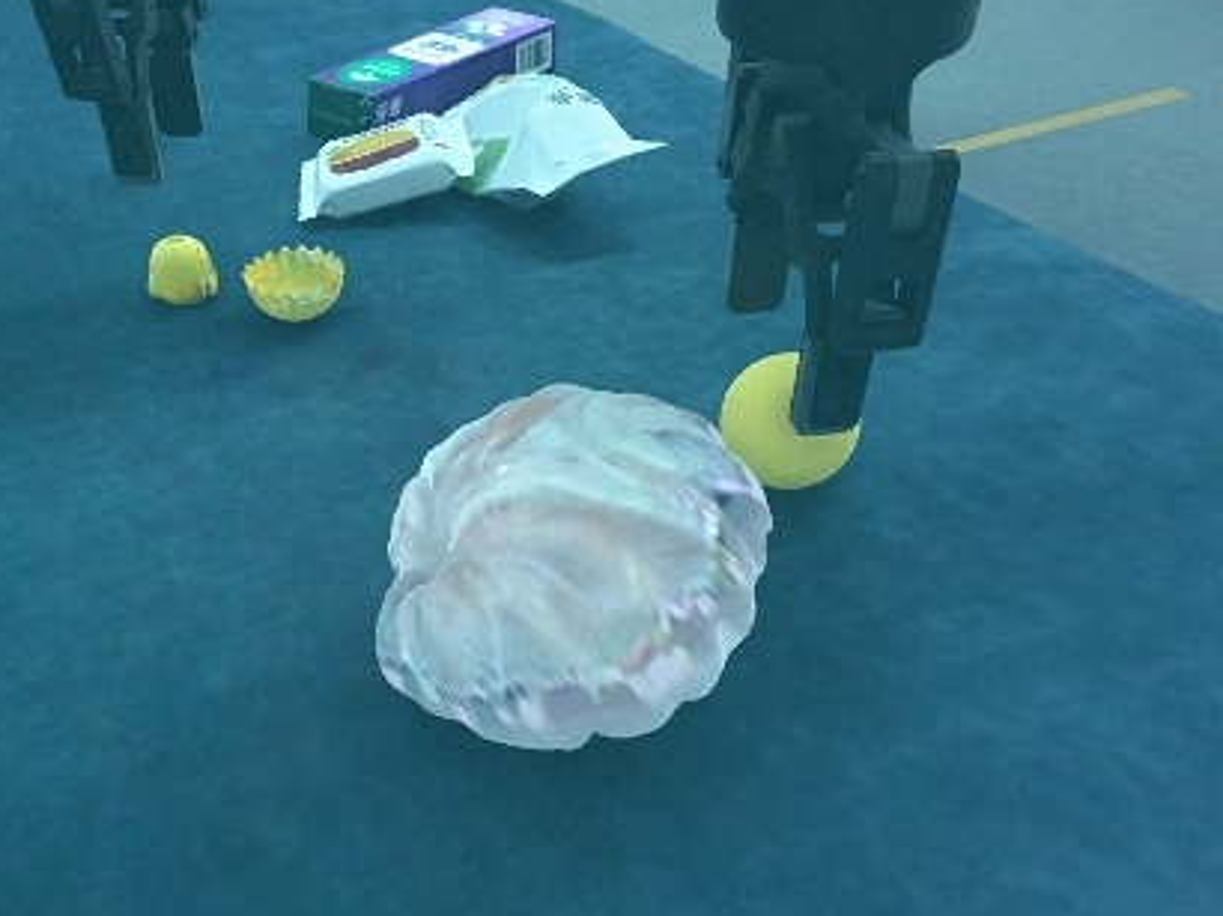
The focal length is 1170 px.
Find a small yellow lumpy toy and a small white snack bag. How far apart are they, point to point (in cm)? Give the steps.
Small yellow lumpy toy: at (180, 264), depth ≈ 56.0 cm
Small white snack bag: at (377, 171), depth ≈ 62.7 cm
Difference across the image ≈ 11.0 cm
Depth difference = 62.7 - 56.0 = 6.7 cm
Distance = √(difference across the image² + depth difference²) = √(11.0² + 6.7²) = 12.9 cm
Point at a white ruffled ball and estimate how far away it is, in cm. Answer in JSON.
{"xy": [553, 541], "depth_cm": 29.4}
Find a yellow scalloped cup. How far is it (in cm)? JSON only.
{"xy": [302, 284], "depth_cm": 57.4}
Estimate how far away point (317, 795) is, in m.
0.344
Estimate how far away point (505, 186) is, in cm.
60.9
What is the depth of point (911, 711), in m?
0.361
